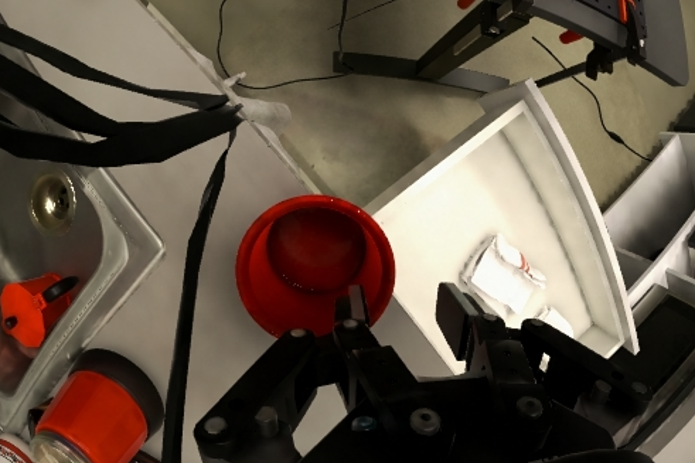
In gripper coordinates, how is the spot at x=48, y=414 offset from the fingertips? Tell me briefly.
27.4cm left, 12.1cm down and 0.7cm forward in the hand's frame.
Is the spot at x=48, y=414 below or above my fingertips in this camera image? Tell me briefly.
In the camera image, the spot at x=48, y=414 is below the fingertips.
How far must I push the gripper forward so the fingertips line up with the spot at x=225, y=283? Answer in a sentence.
That'd be 10.6cm.
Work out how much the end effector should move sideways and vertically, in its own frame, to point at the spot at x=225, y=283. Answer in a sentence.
To line the gripper up with the spot at x=225, y=283 in its own frame, it should move 12.0cm left and 3.6cm down.
